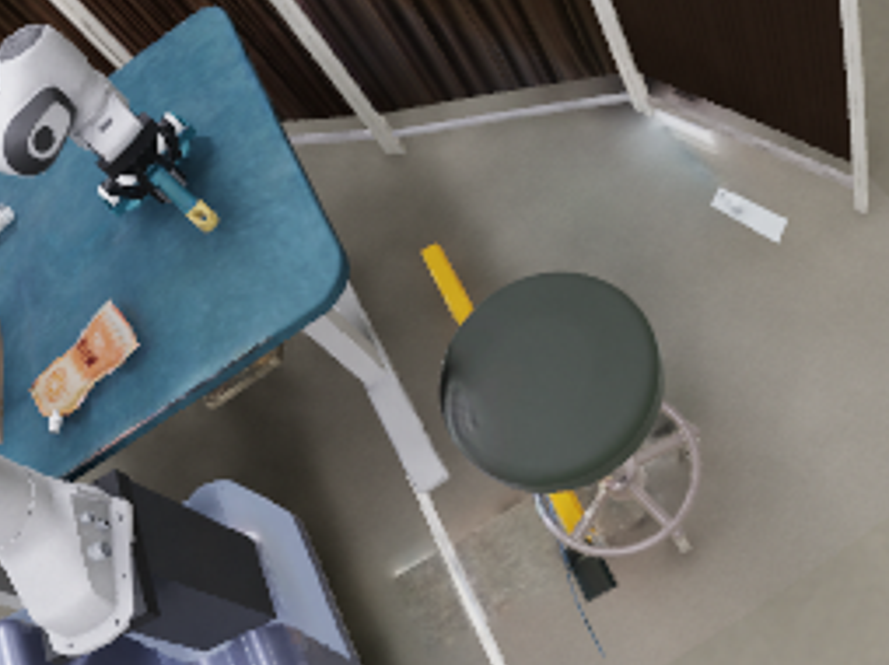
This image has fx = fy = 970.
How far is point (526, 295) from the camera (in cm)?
135.8
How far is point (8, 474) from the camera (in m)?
1.01
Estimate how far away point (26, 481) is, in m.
1.03
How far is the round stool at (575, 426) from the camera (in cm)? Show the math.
Real span: about 26.8 cm
Edge pixels: (480, 471), (664, 386)
Apparent span = sqrt((664 - 480)^2 + (471 - 386)^2) = 203 px
Distance from the camera = focal length * real span / apparent span = 970 * 26.8 / 203 = 128.1 cm
